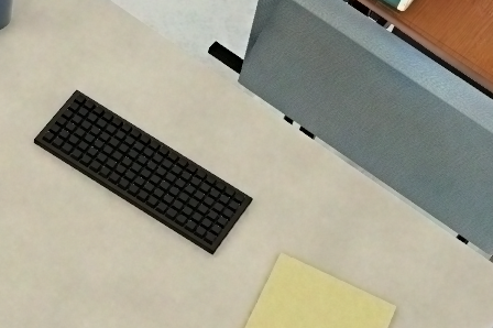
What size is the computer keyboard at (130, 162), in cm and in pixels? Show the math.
Physical size ≈ 35.6 cm
Edge pixels: (54, 115), (233, 227)
Size in the image = √((233 − 54)² + (227 − 115)²) = 211 px
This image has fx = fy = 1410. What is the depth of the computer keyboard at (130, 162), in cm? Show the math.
Distance = focal length × physical size ÷ size in the image = 1410 × 35.6 ÷ 211 = 237.9 cm
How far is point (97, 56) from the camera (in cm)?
247.2
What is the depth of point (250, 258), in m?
2.326
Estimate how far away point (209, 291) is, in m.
2.287
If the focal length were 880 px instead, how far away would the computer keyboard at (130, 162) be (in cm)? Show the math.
Distance = focal length × physical size ÷ size in the image = 880 × 35.6 ÷ 211 = 148.5 cm
